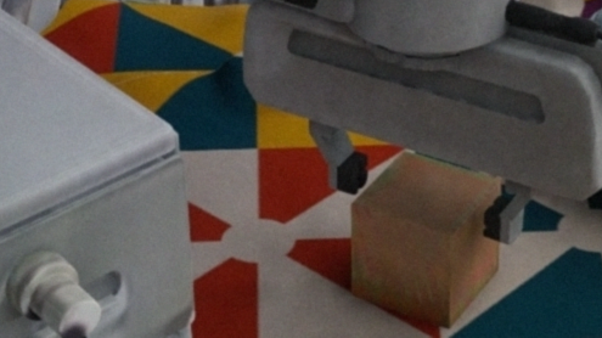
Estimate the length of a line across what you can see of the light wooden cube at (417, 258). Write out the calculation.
Real size ≈ 8.3 cm
Opposite edges: (402, 312), (446, 163)
Size in pixels = √((446 - 402)² + (312 - 163)²) = 155 px
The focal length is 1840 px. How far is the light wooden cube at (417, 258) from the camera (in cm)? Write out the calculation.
Distance from the camera = focal length · real size / size in pixels = 1840 · 8.3 / 155 = 98.5 cm
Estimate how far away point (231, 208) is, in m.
1.071
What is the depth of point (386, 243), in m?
0.963
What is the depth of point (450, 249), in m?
0.940
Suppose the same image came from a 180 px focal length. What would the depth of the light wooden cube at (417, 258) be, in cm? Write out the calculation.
Distance from the camera = focal length · real size / size in pixels = 180 · 8.3 / 155 = 9.6 cm
